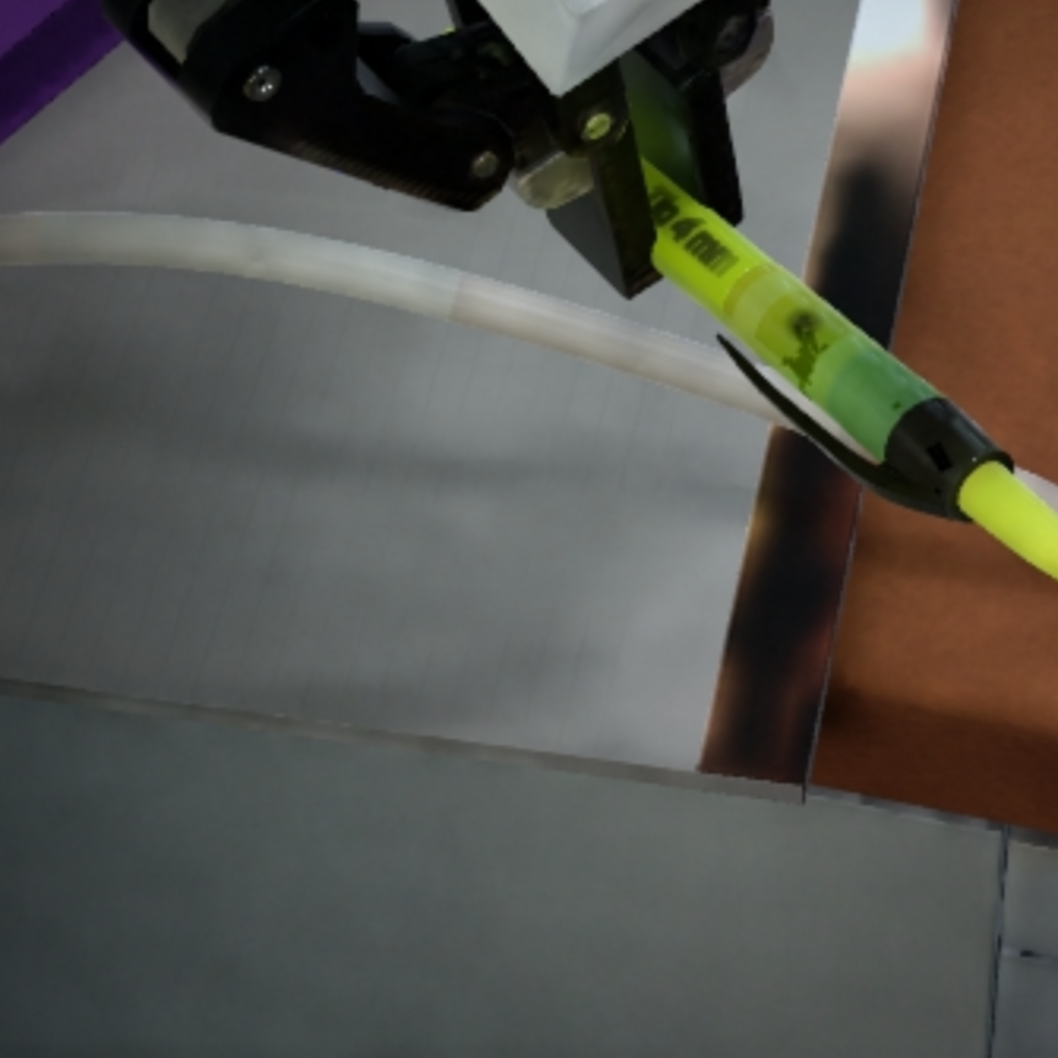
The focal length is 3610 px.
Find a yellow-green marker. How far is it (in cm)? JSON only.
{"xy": [680, 222], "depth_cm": 53.2}
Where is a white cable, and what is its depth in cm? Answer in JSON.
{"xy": [579, 339], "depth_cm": 61.1}
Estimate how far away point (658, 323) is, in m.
0.668
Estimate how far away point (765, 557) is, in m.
0.636
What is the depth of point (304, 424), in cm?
65.4
